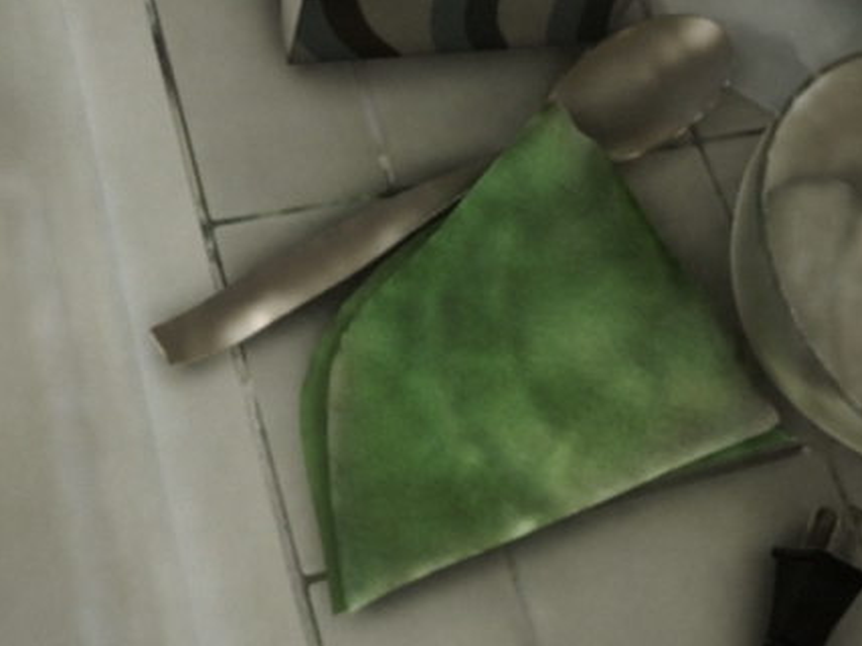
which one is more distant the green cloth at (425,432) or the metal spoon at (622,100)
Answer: I think the metal spoon.
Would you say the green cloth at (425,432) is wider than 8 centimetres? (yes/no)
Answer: yes
